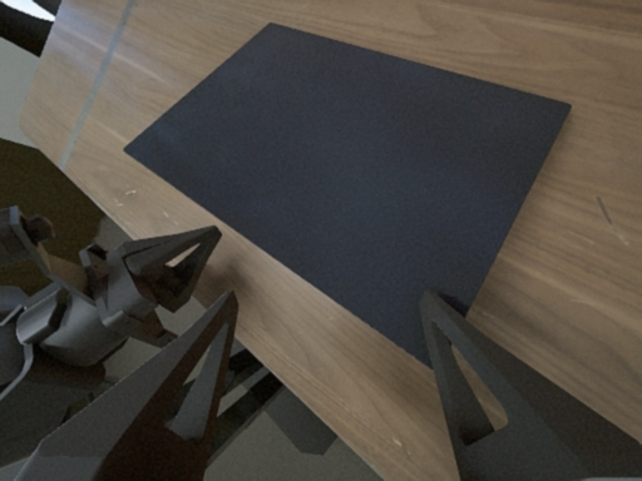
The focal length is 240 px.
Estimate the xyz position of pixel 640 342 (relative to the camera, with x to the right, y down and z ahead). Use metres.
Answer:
(0.216, 0.069, 0.162)

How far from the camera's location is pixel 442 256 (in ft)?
0.467

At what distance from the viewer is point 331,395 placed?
23.2 centimetres

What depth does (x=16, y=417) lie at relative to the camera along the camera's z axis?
16.3cm

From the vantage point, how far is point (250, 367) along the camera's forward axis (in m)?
0.646

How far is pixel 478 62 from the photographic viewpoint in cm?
20.7

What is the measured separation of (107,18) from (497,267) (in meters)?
0.672

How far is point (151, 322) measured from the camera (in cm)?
21.1

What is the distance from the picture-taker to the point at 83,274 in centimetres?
19.0

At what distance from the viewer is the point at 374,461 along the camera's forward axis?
0.215m

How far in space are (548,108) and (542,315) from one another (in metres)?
0.153

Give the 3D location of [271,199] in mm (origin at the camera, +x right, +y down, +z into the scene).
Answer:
(-36, -30, 174)

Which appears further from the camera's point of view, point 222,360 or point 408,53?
point 408,53

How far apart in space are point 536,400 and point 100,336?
262mm

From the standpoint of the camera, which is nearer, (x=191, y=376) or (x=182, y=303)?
(x=182, y=303)

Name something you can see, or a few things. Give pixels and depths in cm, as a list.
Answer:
- closed laptop (401, 189): 16.4 cm

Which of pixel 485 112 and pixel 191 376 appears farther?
pixel 191 376

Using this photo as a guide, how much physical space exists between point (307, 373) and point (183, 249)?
0.170m
